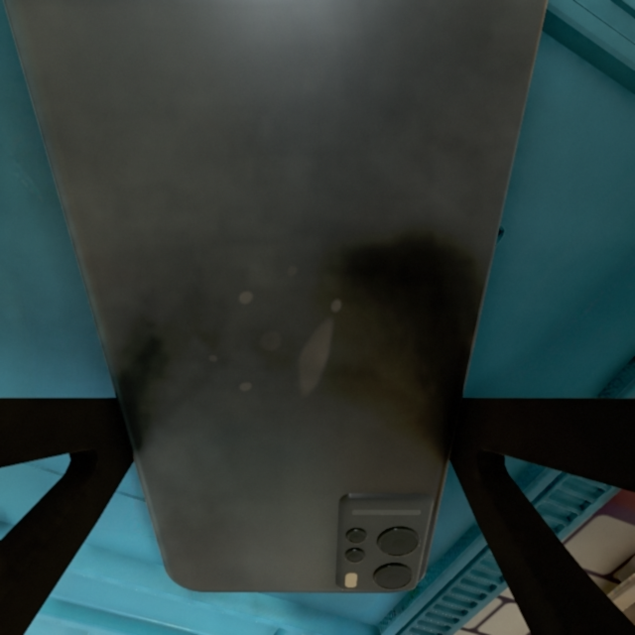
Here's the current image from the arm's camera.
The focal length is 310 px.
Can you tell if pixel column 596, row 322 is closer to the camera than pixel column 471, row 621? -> Yes.
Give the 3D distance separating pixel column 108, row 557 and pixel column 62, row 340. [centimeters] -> 9.4
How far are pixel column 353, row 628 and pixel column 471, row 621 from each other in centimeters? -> 6.0
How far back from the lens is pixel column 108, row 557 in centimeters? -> 12.2
